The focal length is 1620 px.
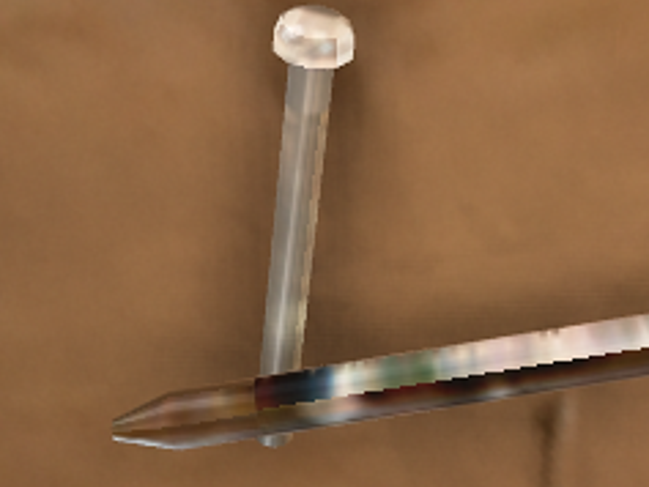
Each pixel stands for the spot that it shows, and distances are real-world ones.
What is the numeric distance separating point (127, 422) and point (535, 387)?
3.2 centimetres

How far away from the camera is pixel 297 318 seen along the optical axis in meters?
0.13

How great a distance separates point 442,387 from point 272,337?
0.051 feet

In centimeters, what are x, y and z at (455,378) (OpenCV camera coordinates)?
(1.0, 1.0, 12.2)

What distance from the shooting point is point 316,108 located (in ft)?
0.38

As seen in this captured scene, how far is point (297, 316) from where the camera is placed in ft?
0.42

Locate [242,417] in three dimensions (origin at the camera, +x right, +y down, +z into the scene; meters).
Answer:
(-0.006, 0.013, 0.125)

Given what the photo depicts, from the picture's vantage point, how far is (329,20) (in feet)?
0.37

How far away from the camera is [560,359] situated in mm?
121

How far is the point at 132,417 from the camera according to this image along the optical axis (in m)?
0.13

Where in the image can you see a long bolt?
(316, 64)

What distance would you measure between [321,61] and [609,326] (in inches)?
1.17

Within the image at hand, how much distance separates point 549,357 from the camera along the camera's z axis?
12.1 cm

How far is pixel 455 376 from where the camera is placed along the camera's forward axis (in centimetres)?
12.2
